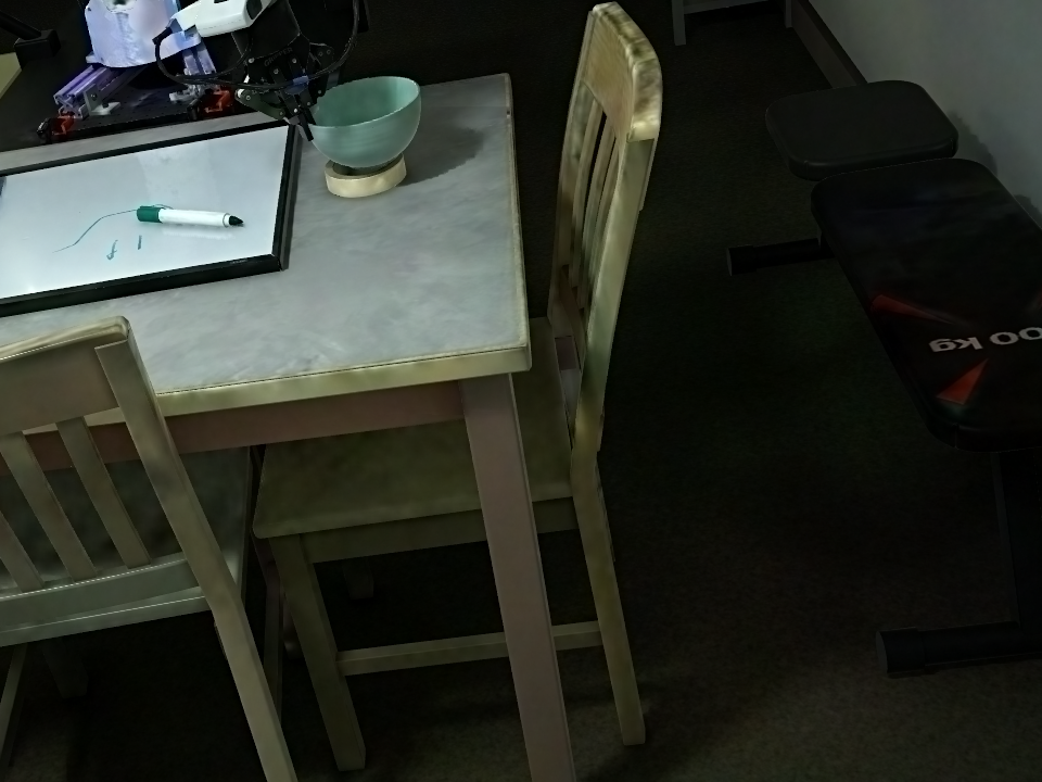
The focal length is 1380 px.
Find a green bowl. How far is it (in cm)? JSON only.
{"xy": [348, 133], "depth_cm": 163.3}
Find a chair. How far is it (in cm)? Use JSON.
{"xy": [619, 75], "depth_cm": 162.0}
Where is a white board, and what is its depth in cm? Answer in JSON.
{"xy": [64, 250], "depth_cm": 170.2}
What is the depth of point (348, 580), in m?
2.22
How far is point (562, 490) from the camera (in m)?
1.66
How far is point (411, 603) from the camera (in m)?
2.21
